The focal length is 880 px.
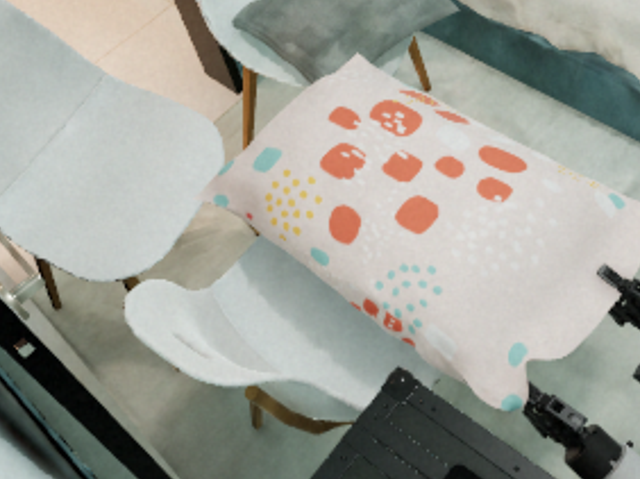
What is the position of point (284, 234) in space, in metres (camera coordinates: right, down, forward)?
(-0.058, -0.010, 1.472)

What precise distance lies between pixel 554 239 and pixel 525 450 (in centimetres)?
63.1

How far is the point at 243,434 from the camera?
77.90 inches

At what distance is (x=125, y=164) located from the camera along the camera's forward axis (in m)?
1.923

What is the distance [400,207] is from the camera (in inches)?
54.95

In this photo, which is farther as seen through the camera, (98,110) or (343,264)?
(98,110)

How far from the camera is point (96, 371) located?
84.24 inches

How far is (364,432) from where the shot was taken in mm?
1024

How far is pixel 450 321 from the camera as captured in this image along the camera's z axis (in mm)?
1306

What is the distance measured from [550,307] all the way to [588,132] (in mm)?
1008

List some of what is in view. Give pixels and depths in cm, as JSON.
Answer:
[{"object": "pink patterned pillow", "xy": [357, 171], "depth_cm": 144.4}, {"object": "chair", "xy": [91, 137], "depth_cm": 198.0}]

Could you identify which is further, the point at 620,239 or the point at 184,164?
the point at 184,164

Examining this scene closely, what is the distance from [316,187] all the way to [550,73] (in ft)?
3.326

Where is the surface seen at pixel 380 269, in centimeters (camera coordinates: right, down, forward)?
(9.4, 4.4, 137.6)

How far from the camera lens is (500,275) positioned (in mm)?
1333

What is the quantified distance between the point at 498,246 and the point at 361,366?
359 mm

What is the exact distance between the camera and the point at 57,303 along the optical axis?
2230 mm
